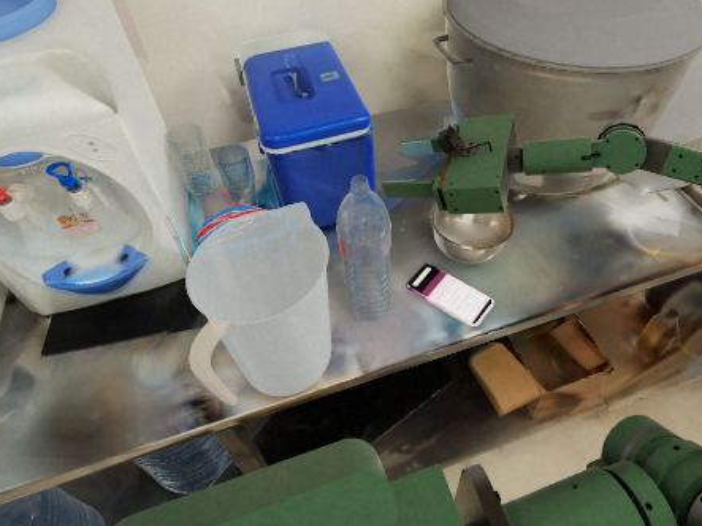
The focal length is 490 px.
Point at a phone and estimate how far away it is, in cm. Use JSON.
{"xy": [458, 301], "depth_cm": 95.5}
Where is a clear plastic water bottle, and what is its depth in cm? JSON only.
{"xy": [370, 278], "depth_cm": 83.9}
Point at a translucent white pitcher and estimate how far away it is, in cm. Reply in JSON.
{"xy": [246, 263], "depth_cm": 81.2}
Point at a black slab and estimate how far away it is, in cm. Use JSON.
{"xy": [137, 323], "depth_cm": 93.9}
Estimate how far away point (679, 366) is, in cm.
159.0
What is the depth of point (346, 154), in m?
0.955
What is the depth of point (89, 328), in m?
0.933
